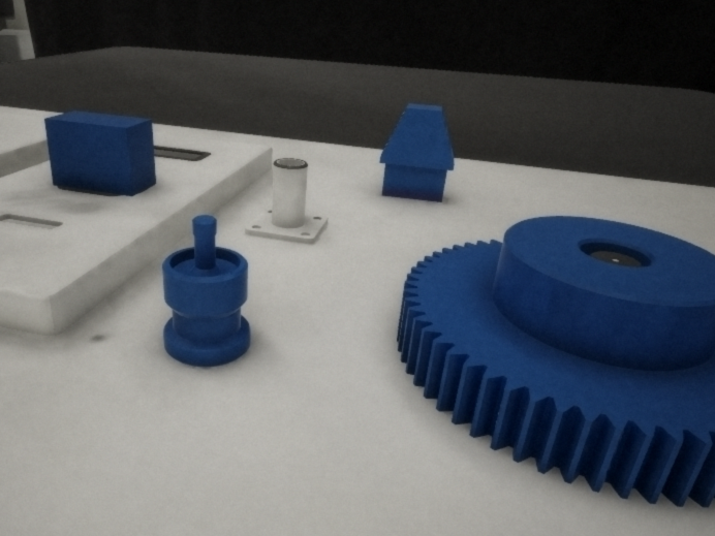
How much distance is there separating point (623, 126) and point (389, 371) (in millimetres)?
336

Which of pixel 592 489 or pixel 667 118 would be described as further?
pixel 667 118

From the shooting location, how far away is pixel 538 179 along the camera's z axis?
21.5 cm

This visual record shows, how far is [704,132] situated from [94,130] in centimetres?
36.5

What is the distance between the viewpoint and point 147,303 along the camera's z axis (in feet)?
0.35

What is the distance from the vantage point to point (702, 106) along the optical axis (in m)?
0.49

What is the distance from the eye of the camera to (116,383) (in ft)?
0.27

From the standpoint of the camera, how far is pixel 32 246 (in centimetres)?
10.4

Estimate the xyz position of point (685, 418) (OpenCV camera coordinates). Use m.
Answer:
(0.039, 0.018, 0.074)

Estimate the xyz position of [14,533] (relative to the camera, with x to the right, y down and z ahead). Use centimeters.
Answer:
(-3.6, 2.8, 5.8)

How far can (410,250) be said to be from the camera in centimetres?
14.2

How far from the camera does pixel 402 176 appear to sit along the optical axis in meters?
0.18

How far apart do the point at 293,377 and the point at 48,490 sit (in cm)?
3.7

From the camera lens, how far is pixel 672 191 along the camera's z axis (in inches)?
8.41

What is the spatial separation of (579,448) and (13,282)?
0.09 meters

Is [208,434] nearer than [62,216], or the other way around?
[208,434]

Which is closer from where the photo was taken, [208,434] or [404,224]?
[208,434]
